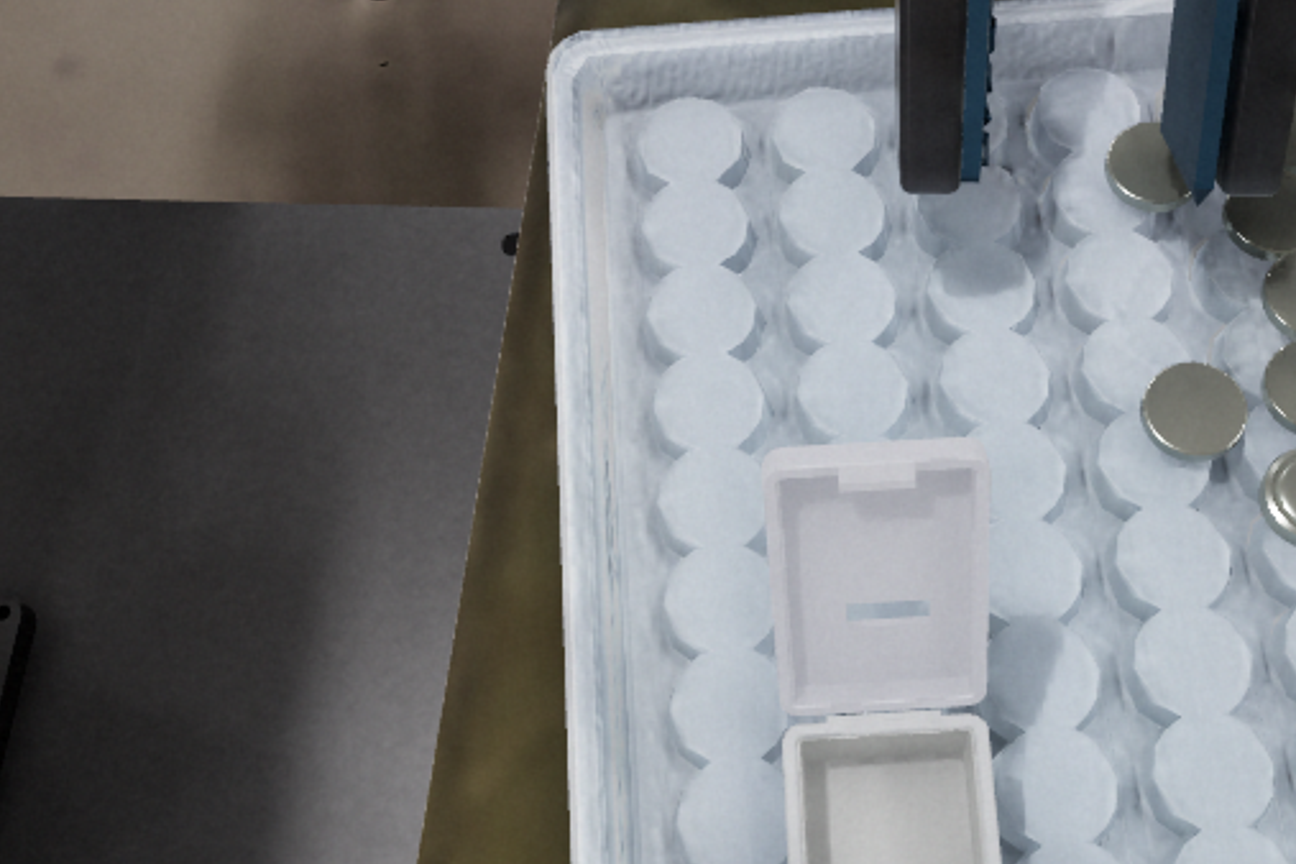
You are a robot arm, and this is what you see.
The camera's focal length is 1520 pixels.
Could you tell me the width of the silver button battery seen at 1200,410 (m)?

0.011 metres

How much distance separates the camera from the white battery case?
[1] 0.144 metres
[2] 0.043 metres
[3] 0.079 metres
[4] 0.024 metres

1

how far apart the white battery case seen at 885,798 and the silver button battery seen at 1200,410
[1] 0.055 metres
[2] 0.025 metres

1

